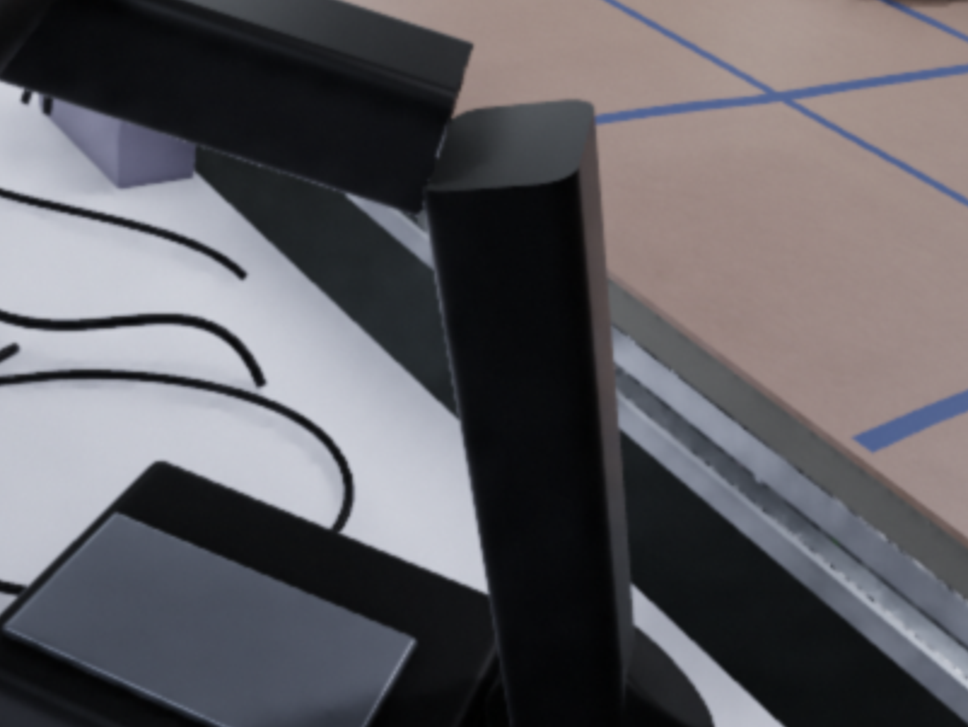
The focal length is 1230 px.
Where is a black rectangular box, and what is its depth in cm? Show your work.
Location: (131, 578)
Opposite edges: (57, 568), (378, 713)
Size in the image = √((378 - 57)² + (713 - 568)²) = 352 px
Actual size ≈ 11.5 cm
Distance = focal length · actual size / size in the image = 1230 · 11.5 / 352 = 40.2 cm
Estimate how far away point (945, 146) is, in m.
0.670
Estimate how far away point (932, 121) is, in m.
0.696
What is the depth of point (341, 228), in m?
2.044
